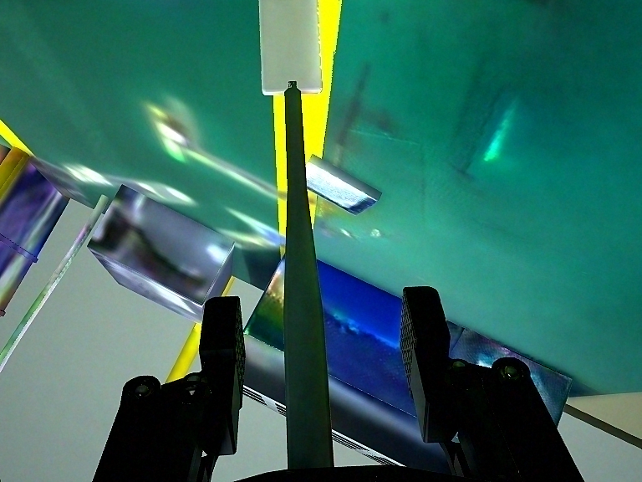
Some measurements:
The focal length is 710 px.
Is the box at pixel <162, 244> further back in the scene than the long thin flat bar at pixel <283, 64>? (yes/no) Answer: yes
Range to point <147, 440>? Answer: ~14.3 cm
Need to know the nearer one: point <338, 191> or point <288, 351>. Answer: point <288, 351>
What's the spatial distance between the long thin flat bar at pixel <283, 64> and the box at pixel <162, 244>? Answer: ~72.2 cm
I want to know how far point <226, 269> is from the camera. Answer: ~102.5 cm
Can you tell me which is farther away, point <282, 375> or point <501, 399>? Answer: point <282, 375>
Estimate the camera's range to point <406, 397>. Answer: ~76.1 cm
